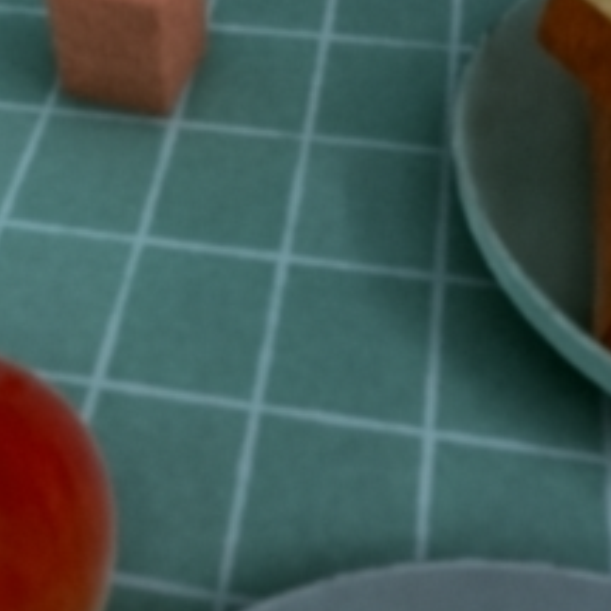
Is it more than 50 cm from the camera to the orange-red cube near (x=140, y=12)?
no
Need depth of the spot at pixel (x=63, y=462) from the camera. Use centimetres.
11.3
How far is it from the spot at pixel (x=567, y=176) over to the orange-red cube near (x=140, y=12)? Use centimetres.
12.1
